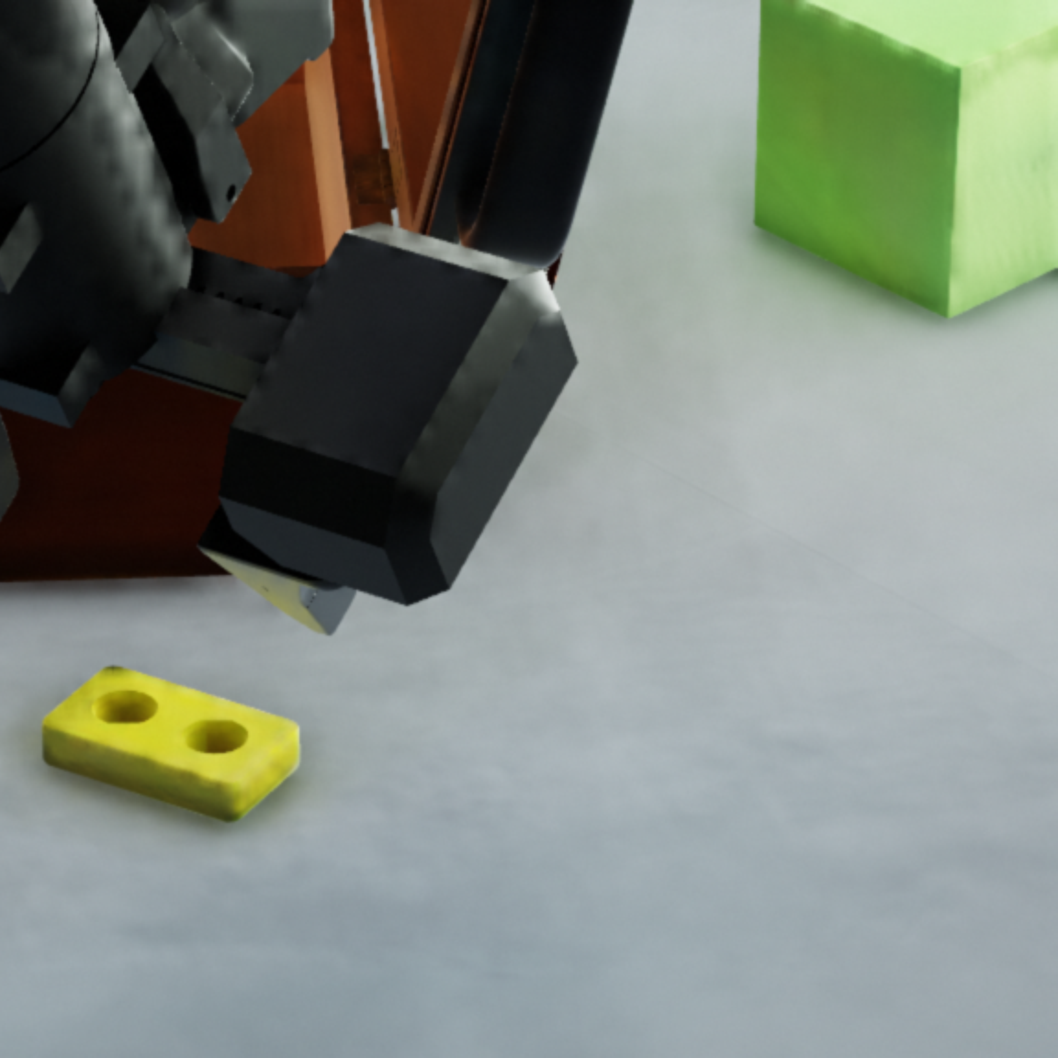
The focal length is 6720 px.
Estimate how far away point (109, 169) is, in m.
1.154
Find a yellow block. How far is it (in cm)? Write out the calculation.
Pixel: (177, 737)
Edges: (55, 707), (284, 779)
Apparent span = sqrt((284 - 55)^2 + (779 - 707)^2) = 240 px
True span: about 4.7 cm
Distance = focal length * true span / apparent span = 6720 * 4.7 / 240 = 131.6 cm
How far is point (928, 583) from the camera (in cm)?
135.2
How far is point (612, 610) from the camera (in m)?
1.345
